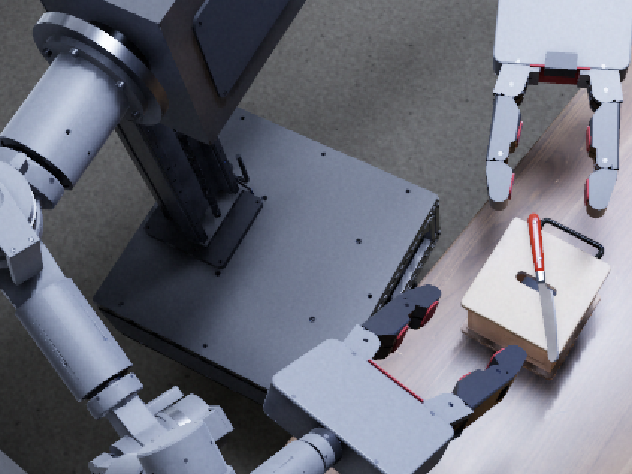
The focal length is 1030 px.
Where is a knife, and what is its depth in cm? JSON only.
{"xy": [546, 301], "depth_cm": 137.2}
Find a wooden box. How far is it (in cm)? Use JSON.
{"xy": [571, 280], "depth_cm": 138.4}
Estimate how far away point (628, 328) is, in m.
1.473
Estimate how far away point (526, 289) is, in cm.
138.4
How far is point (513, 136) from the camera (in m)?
1.332
